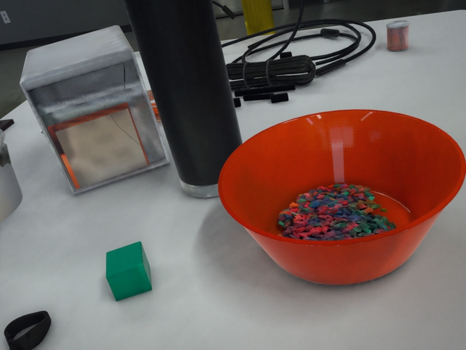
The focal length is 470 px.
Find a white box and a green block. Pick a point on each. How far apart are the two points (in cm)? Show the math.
White box: at (102, 67), depth ≈ 46.8 cm
Green block: at (130, 260), depth ≈ 36.2 cm
Offset across the image ≈ 18.0 cm
Depth offset = 46.8 - 36.2 = 10.6 cm
Straight-line distance = √(offset across the image² + depth offset²) = √(18.0² + 10.6²) = 20.9 cm
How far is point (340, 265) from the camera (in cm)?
30.3
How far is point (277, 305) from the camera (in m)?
0.331
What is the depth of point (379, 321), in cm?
30.3
